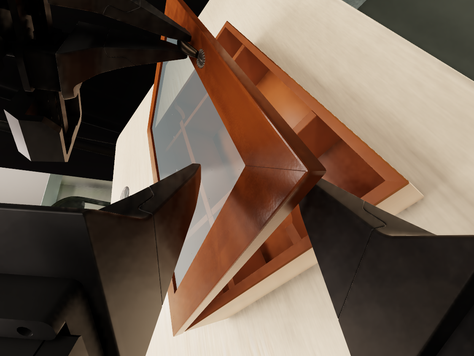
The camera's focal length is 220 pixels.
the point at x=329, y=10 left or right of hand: Right.
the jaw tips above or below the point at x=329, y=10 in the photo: Below.
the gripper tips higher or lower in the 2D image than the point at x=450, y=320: Higher.
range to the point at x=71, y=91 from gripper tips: 11.1 cm.
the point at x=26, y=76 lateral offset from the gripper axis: Left by 11.8 cm.
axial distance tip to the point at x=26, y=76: 2.1 cm.
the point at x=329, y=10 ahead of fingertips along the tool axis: 16.6 cm.
